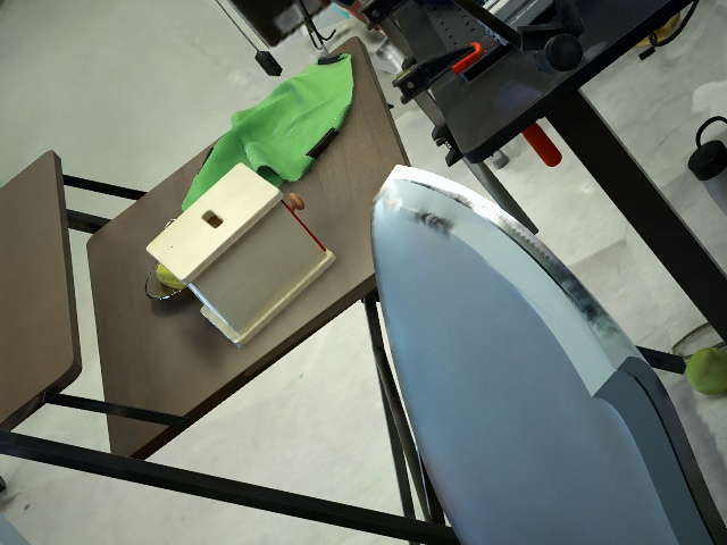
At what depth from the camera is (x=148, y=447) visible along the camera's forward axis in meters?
3.26

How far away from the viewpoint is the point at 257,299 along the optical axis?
10.756ft

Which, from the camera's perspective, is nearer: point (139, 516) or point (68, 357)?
point (68, 357)

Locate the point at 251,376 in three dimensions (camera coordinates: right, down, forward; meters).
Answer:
(-0.124, 0.115, 3.242)

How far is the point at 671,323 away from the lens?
4180mm

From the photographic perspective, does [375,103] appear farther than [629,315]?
No

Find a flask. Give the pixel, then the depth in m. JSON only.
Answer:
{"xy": [710, 153], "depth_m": 3.924}

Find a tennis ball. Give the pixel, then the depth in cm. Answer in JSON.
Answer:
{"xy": [715, 374], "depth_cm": 391.7}

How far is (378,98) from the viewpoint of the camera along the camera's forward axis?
355.8 cm

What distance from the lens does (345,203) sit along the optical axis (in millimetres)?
3392

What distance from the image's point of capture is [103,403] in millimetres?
3226

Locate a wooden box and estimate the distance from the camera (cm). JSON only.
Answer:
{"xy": [256, 256], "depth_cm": 326.5}

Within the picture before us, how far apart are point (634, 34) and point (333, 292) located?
438 mm

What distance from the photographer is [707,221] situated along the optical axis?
433.1cm

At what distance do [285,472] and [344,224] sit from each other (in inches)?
51.70

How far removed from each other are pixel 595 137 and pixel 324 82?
39.3 centimetres

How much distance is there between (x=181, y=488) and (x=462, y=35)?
2.032 ft

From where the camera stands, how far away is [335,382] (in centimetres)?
473.0

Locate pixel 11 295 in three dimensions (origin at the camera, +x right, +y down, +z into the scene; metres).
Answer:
(-0.418, 0.028, 3.481)
